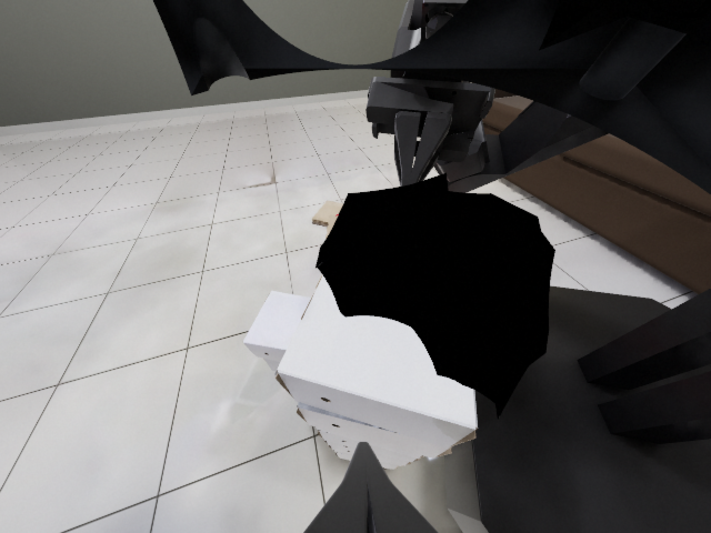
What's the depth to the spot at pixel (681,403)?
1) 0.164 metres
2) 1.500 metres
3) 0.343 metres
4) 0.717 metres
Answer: 3
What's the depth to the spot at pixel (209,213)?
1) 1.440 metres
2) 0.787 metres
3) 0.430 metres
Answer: 1
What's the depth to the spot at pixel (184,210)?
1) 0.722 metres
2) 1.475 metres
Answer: 2
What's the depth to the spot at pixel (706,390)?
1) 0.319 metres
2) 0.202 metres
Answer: 1
